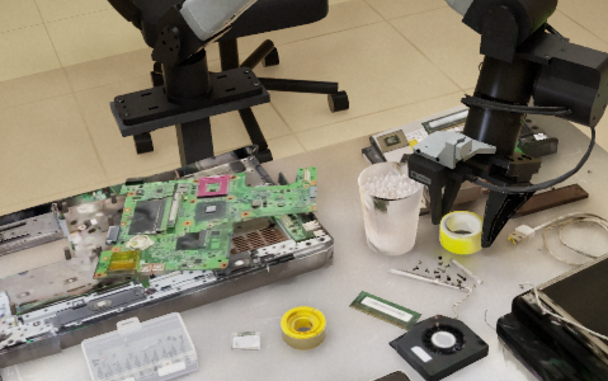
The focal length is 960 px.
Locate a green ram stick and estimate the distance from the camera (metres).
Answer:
[401, 315], 0.969 metres

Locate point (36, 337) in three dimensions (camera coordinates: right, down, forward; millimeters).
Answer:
(-261, 143, 931)

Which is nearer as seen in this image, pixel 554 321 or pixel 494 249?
pixel 554 321

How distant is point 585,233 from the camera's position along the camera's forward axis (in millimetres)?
1063

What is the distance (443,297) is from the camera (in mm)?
990

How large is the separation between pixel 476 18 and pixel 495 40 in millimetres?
29

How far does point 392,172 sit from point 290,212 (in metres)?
0.122

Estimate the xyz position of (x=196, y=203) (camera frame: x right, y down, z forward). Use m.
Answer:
(-0.124, 0.015, 1.102)

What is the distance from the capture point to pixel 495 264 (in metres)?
1.028

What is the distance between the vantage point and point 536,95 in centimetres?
96.3

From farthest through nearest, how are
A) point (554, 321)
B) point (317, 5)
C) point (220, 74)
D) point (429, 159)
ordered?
point (317, 5) > point (220, 74) > point (429, 159) > point (554, 321)

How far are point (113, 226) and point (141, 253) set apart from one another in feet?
0.211

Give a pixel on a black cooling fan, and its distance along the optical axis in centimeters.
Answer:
(439,354), 91.0 centimeters

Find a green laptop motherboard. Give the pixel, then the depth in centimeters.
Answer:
[163,210], 109.1 centimeters

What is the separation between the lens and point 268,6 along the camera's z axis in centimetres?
230.3

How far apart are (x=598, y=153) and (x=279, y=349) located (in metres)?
0.494

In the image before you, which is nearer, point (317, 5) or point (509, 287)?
point (509, 287)

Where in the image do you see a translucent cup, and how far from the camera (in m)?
(390, 229), 1.019 m

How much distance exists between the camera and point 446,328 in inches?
37.08

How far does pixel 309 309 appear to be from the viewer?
96.0cm

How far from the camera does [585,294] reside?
90.5 cm

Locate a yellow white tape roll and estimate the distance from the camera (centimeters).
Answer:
[460,240], 103.2 centimeters

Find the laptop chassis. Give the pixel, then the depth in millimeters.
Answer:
(85, 307), 963 millimeters
